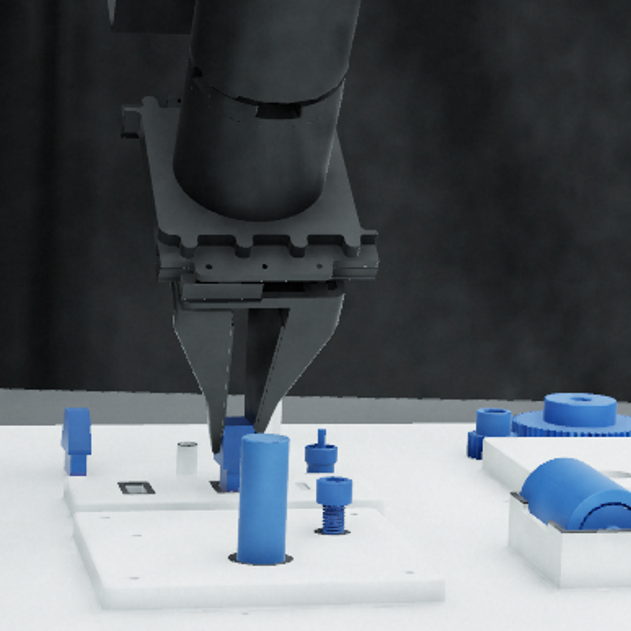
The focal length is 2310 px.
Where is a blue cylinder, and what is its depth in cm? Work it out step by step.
Location: (256, 535)
Edge pixels: (260, 563), (266, 433)
Apparent span = sqrt((266 - 260)**2 + (563 - 433)**2) = 130 px
Physical span ~ 4.3 cm
Depth = focal length * physical span / apparent span = 2310 * 4.3 / 130 = 76.4 cm
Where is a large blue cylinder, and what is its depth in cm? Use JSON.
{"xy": [563, 491], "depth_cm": 80.5}
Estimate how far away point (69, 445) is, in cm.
93.2
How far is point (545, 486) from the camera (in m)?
0.820
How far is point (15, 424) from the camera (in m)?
1.092
